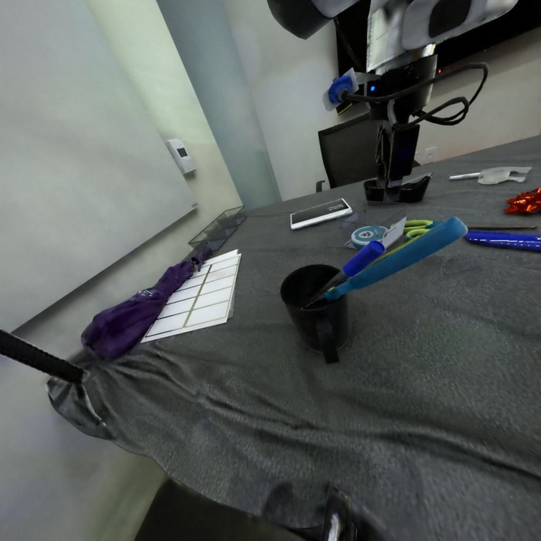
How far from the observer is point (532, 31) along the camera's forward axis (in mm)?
1053

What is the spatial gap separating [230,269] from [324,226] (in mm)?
319

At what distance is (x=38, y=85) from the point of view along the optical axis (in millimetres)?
397

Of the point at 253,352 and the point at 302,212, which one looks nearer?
the point at 253,352

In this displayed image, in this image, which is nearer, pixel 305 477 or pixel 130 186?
pixel 305 477

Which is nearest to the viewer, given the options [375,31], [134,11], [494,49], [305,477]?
[305,477]

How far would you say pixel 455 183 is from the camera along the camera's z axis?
0.495 meters

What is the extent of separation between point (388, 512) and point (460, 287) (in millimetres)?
282

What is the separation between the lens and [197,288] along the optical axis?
1.652 ft

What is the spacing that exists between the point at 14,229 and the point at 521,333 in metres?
0.827

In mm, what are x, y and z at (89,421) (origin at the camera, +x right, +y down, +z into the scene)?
(-305, 255, 296)

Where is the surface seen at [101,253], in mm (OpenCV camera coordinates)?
(-456, -46, 474)

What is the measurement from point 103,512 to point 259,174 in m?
2.328

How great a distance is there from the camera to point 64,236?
1.362 ft

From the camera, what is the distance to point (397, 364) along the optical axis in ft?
0.700

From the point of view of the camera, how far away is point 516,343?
7.59 inches

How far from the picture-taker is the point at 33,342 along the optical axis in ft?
1.237
